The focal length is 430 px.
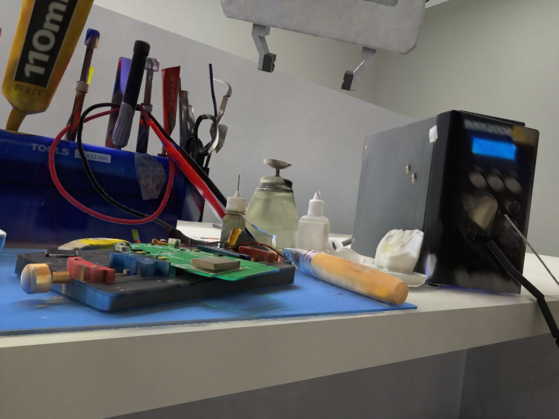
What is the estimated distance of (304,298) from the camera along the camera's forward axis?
28.1 centimetres

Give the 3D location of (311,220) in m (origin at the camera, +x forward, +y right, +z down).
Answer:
(0.452, 0.034, 0.011)

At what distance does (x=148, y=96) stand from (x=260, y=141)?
71.2 cm

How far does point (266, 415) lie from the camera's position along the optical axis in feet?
3.96

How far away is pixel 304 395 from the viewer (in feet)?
4.22

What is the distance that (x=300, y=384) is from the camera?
4.178 ft

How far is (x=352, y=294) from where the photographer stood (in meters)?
0.32

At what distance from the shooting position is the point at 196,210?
1.442ft

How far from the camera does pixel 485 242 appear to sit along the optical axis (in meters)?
0.42

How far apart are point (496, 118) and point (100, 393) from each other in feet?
1.37

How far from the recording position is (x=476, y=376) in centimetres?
176.9

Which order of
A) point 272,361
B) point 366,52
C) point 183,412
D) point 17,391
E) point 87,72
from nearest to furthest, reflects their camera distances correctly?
point 17,391, point 272,361, point 87,72, point 366,52, point 183,412

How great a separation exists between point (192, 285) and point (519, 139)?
1.193 feet

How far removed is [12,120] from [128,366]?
0.28 meters

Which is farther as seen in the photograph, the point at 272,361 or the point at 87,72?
the point at 87,72

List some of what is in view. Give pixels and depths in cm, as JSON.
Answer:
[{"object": "white dropper bottle", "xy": [308, 234], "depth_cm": 45.1}, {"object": "green circuit board", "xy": [201, 261], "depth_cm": 23.9}, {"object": "large yellow glue tube", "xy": [58, 34], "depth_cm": 34.5}, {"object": "small flux bottle", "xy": [228, 223], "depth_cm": 39.6}]

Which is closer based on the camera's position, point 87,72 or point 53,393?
point 53,393

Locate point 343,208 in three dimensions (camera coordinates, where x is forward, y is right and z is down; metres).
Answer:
(1.321, 0.196, -0.003)
